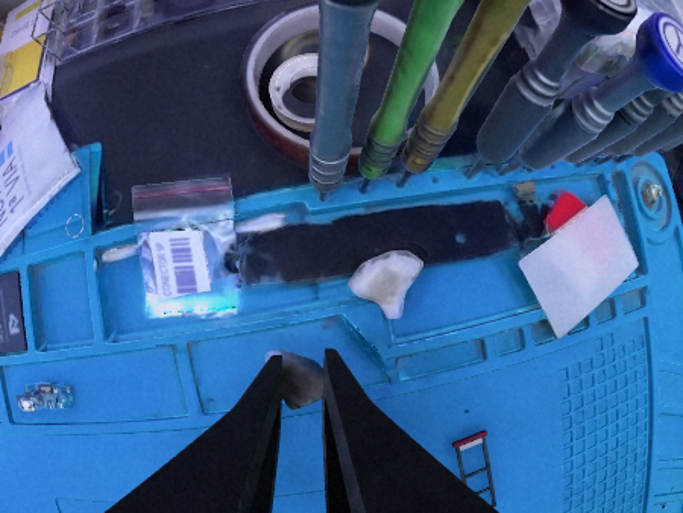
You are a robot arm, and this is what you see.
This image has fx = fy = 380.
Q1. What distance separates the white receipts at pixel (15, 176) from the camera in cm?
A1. 14.4

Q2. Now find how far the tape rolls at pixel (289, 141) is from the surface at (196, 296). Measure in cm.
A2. 7.3

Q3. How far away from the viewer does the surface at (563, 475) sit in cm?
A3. 14.6

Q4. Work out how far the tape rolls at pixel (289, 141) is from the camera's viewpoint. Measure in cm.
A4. 14.7

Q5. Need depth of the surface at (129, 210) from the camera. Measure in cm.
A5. 15.4

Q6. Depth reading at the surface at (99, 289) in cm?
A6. 13.8

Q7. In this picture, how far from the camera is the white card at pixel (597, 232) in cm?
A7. 15.1

